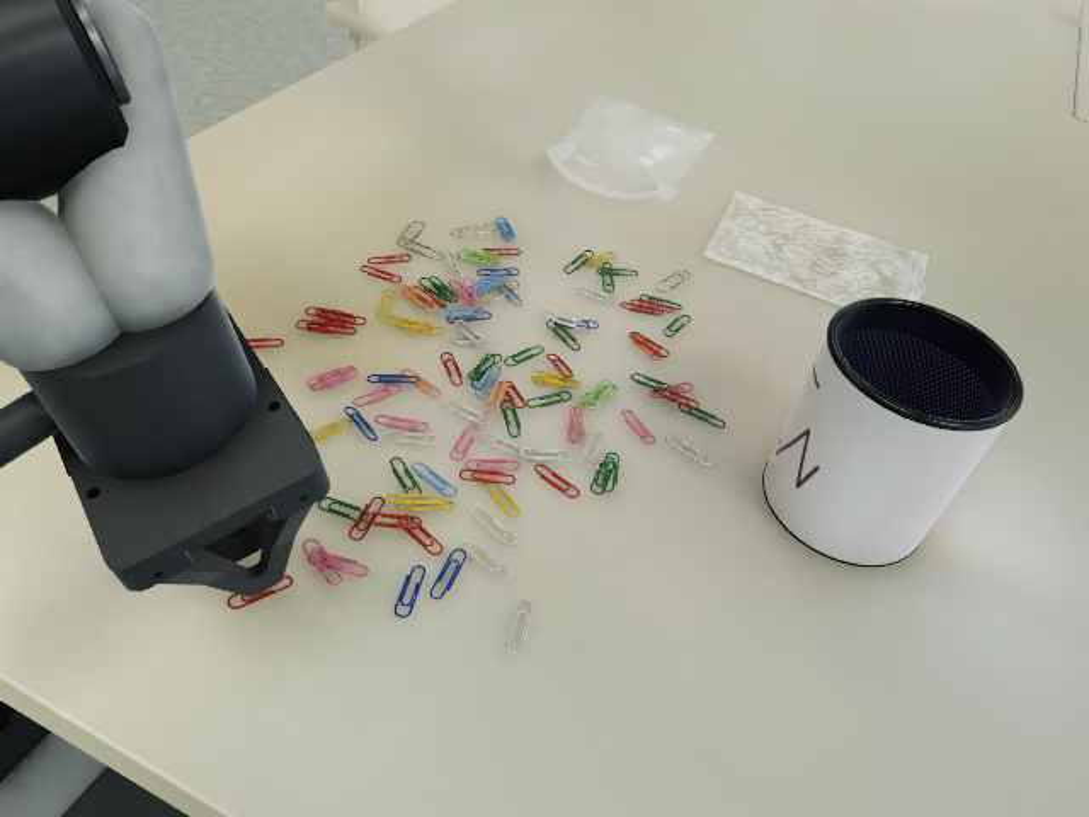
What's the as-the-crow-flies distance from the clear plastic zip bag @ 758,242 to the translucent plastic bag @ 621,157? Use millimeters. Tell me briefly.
~131 millimetres
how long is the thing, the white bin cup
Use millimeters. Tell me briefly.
Probably 127 millimetres.
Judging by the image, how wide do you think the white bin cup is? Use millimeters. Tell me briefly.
That'd be about 81 millimetres.
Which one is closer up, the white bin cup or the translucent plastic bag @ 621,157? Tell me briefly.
I'd say the white bin cup.
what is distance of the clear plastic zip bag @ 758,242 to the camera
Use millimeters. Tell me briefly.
Estimated at 618 millimetres.
